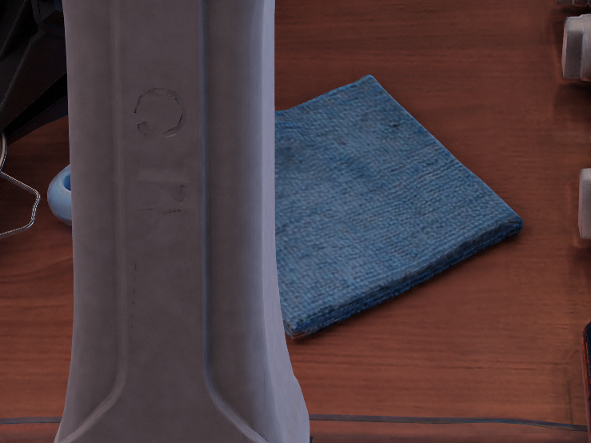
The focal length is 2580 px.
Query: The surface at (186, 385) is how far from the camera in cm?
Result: Maybe 64.1 centimeters.
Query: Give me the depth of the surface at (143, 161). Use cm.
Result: 61.9 centimeters, roughly.
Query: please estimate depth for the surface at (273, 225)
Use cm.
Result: Approximately 66.7 centimeters.
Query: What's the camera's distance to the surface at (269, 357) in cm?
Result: Close to 65.0 centimeters.
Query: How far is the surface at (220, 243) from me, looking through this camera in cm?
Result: Maybe 62.8 centimeters.
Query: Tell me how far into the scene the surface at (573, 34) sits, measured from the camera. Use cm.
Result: Close to 99.8 centimeters.
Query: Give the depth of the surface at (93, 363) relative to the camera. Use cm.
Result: Roughly 64.3 centimeters.
